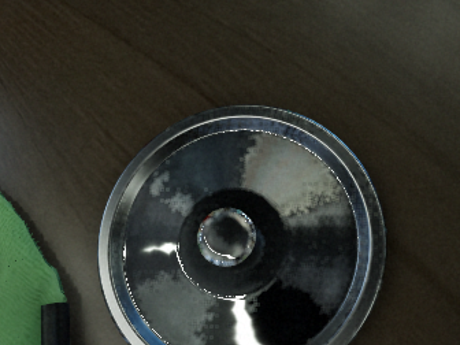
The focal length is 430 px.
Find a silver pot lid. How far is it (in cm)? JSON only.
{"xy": [233, 216], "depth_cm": 13.0}
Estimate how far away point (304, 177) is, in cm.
13.9
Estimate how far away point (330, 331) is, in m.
0.13
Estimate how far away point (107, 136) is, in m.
0.17
